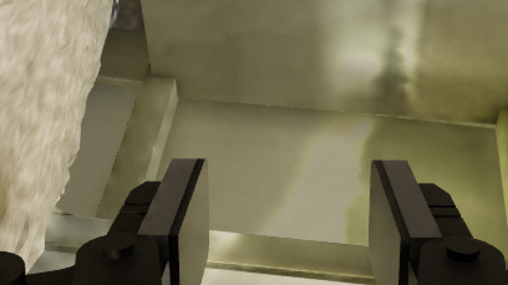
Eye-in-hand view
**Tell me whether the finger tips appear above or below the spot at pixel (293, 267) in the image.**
Above.

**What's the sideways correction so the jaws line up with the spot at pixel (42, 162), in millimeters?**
Left 58 mm.

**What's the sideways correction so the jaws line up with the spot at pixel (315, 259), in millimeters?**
Right 10 mm.

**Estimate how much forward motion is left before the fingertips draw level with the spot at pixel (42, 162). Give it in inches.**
1.0 in.

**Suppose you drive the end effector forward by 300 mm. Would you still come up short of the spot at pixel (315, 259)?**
No.

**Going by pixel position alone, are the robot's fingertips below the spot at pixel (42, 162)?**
Yes.

